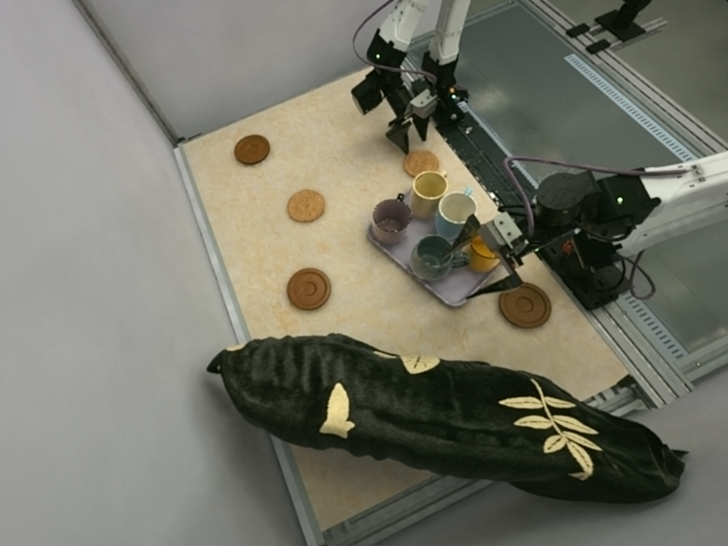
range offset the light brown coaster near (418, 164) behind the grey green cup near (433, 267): 8.3in
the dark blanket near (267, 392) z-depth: 16.5in
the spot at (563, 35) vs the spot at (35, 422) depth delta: 38.4in
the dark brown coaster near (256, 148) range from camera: 39.6in
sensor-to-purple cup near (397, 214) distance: 34.6in
